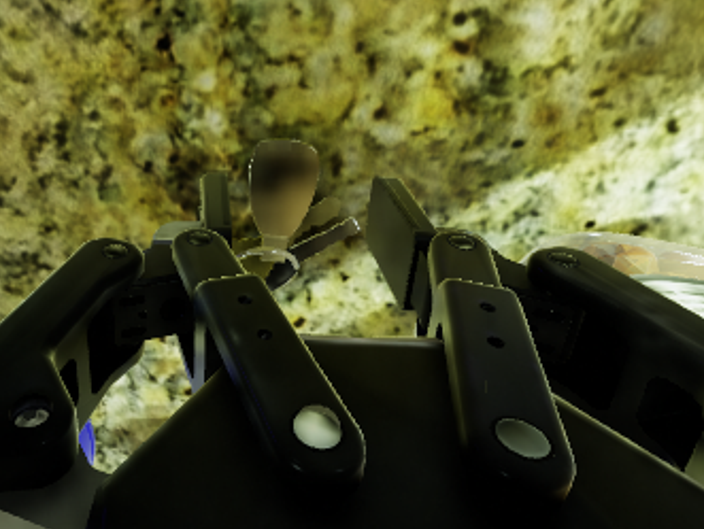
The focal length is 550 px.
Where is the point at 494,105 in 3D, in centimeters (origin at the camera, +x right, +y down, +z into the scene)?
(4.5, -5.8, 21.0)

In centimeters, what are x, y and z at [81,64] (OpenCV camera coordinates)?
(-9.3, -6.8, 16.5)

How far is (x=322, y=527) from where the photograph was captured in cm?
7.3

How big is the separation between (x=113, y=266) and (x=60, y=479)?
0.139ft

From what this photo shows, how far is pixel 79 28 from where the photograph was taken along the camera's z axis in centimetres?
15.9

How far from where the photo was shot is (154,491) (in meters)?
0.07

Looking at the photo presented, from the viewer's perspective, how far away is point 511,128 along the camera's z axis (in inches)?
8.53

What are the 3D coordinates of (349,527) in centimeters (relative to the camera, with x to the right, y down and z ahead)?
(-0.3, 3.0, 7.4)

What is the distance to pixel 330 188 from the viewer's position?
213 mm

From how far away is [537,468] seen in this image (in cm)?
7.9

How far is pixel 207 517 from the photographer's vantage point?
0.07 m

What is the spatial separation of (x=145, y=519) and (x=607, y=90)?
0.21 metres

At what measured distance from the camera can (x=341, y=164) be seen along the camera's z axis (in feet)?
0.69

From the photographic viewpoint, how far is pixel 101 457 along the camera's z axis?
0.26 metres
